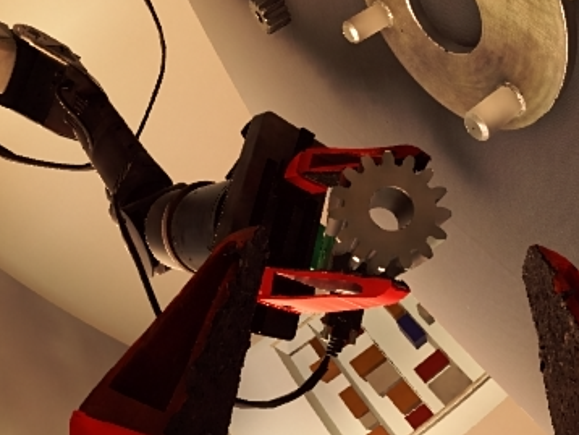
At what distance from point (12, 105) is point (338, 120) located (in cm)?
38.3

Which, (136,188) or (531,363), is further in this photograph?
(531,363)

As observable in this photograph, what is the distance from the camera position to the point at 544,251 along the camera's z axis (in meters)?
0.09

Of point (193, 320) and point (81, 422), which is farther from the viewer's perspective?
point (193, 320)

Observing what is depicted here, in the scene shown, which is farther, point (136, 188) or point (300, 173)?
point (136, 188)

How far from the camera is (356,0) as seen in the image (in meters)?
0.24

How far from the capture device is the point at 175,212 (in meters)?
0.24

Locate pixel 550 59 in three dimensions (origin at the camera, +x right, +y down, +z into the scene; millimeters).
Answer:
(96, -57, 119)

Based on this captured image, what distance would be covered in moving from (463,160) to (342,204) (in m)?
0.15

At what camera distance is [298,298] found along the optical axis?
155mm

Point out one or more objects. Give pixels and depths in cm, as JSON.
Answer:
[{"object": "silver carrier plate", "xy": [497, 81], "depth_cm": 15.8}, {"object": "silver planetary gear", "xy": [395, 249], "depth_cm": 12.8}]

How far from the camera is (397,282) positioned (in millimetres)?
128

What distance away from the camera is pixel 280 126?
20.4 cm

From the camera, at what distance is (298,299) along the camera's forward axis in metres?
0.15

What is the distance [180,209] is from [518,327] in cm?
33.5

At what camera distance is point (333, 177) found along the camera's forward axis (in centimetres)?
18.1

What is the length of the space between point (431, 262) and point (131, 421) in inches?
19.27

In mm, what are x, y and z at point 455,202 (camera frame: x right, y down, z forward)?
(134, -10, 309)
